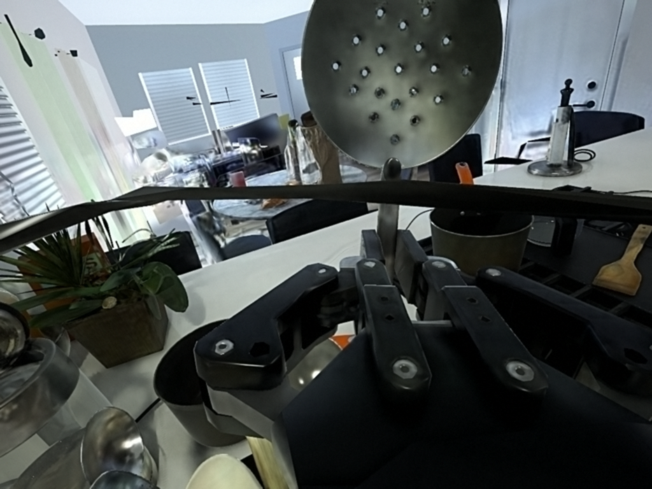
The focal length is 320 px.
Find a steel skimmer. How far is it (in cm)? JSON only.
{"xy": [443, 19], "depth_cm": 13.0}
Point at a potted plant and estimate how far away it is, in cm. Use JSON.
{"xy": [110, 334], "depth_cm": 62.4}
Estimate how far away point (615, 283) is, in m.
0.609
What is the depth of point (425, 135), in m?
0.147
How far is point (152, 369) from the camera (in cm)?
63.8
